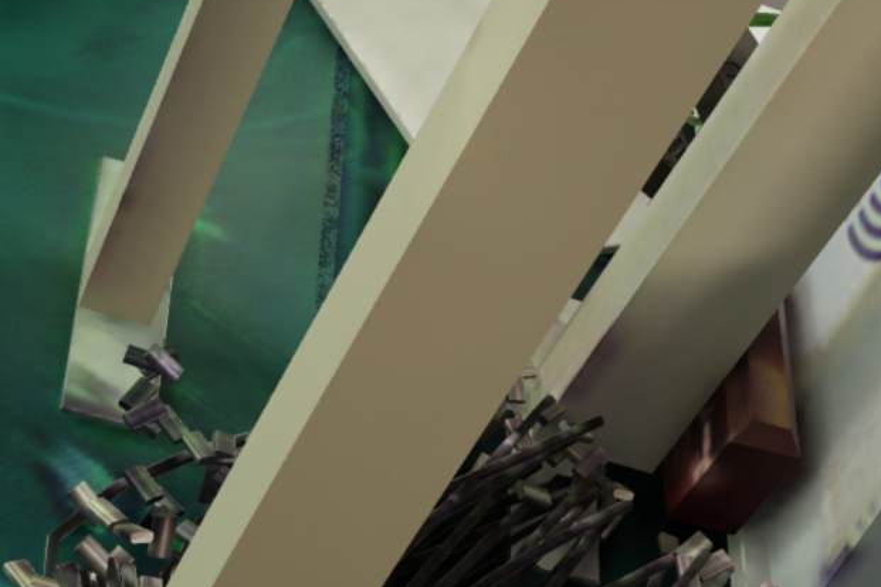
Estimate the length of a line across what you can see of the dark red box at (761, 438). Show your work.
True span ≈ 4.2 cm
Edge pixels: (709, 399), (795, 464)
Span in pixels = √((795 - 709)² + (464 - 399)²) = 108 px
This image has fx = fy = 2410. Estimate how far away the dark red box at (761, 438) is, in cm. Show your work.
Depth = focal length × true span / span in pixels = 2410 × 4.2 / 108 = 93.7 cm
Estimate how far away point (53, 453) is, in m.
0.845
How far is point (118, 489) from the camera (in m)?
0.836
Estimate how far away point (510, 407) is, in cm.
95.2
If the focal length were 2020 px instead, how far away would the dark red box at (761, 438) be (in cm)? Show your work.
Depth = focal length × true span / span in pixels = 2020 × 4.2 / 108 = 78.6 cm
